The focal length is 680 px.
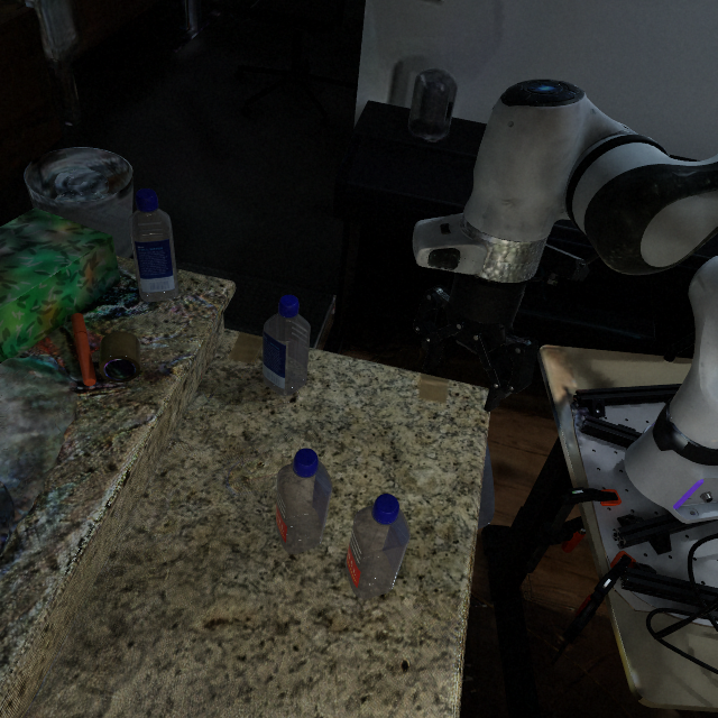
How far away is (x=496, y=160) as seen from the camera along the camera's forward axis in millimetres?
609

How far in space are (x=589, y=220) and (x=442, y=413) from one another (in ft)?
1.89

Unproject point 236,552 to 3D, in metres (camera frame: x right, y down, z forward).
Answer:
(-0.166, 0.262, 0.916)

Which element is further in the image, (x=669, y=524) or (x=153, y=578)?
(x=669, y=524)

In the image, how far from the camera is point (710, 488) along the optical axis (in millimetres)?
1044

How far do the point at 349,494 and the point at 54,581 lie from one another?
41.3 cm

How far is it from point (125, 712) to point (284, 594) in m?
0.23

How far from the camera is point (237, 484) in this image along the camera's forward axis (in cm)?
99.2

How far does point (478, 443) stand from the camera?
1093mm

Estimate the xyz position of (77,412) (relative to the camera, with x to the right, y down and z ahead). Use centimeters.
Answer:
(-37.7, 7.2, 90.9)

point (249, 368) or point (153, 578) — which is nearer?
point (153, 578)

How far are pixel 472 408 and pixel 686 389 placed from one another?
328 mm

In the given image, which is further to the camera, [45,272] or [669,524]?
[669,524]

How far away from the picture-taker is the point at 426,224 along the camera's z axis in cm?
69.7

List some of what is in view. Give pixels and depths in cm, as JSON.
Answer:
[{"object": "empty water bottle", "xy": [311, 496], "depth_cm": 83.3}, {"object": "transparent cover", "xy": [439, 80], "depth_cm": 182.2}]

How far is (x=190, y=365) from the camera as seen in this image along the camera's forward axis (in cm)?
99.9

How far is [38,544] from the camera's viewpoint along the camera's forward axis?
2.533ft

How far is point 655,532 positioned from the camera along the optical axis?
3.478 ft
